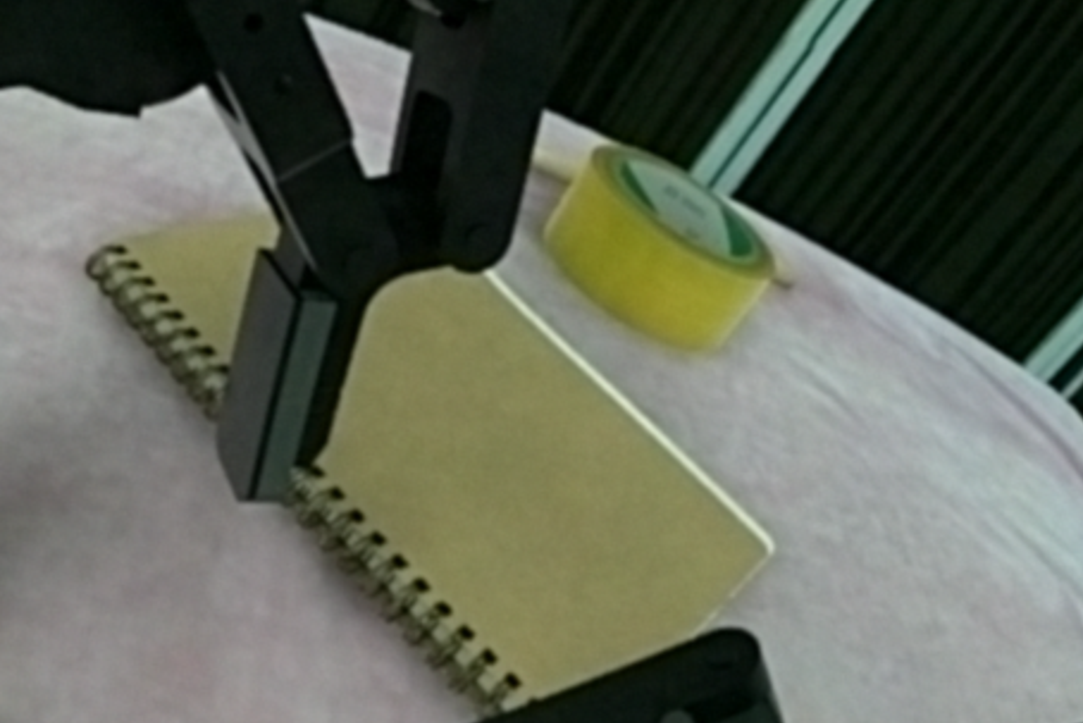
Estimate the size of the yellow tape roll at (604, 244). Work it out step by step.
Real span ≈ 9.9 cm
Opposite edges: (568, 190), (746, 309)
Span in pixels = √((746 − 568)² + (309 − 190)²) = 214 px
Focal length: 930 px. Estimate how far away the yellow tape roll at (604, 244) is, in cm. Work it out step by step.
Depth = focal length × real span ÷ span in pixels = 930 × 9.9 ÷ 214 = 43.0 cm
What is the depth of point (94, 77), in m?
0.10
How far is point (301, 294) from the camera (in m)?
0.13
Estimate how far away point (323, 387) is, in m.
0.14
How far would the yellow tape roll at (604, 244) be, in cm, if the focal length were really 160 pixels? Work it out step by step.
Depth = focal length × real span ÷ span in pixels = 160 × 9.9 ÷ 214 = 7.4 cm
